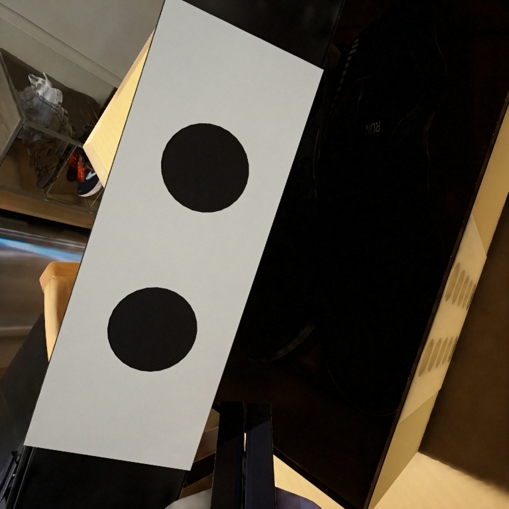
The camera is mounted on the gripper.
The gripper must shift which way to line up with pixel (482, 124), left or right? Right.
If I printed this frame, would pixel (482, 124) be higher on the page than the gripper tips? Yes.
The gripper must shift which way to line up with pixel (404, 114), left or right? Right.
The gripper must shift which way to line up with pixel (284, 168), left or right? Right.
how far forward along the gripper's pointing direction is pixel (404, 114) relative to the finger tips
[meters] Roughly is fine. 0.18 meters.
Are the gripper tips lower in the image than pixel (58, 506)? No.
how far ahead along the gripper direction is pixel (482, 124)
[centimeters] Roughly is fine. 21 centimeters.
